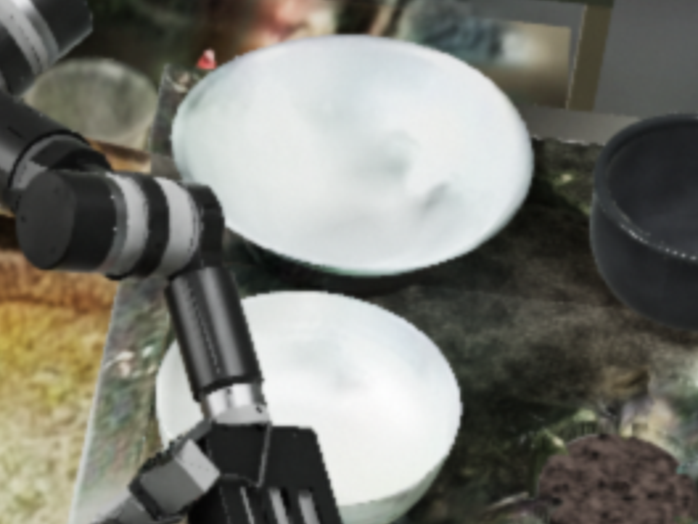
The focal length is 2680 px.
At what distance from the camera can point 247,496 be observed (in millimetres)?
1809

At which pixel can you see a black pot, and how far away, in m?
[678, 197], 2.507 m

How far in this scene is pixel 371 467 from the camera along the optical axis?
2.245 metres

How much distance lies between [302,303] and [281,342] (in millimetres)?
42

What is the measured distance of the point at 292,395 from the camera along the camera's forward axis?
2.295 metres

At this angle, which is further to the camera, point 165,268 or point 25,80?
point 25,80

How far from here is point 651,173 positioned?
8.169ft

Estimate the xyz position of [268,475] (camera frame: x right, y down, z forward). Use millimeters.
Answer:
(-54, 144, 1808)

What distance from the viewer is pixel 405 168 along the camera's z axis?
249.9cm

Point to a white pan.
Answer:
(271, 123)

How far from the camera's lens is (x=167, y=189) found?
1856 millimetres

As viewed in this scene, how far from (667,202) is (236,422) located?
80.2 cm

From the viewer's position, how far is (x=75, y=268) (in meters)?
1.813

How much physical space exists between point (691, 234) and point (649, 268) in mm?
175

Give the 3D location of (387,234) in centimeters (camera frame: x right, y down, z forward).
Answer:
(3.5, -2.5, 244.9)

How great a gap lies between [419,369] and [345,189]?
0.934 feet

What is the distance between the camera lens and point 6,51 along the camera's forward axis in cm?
203.4
